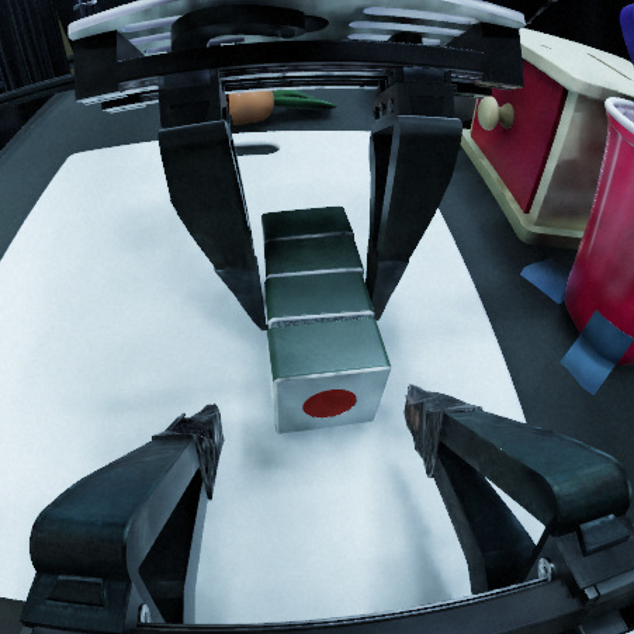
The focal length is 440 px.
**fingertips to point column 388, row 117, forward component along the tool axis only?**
Around 41mm.

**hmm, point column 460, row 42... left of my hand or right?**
Right.

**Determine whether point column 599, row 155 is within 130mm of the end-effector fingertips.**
No.

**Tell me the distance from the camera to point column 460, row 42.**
Around 126mm.

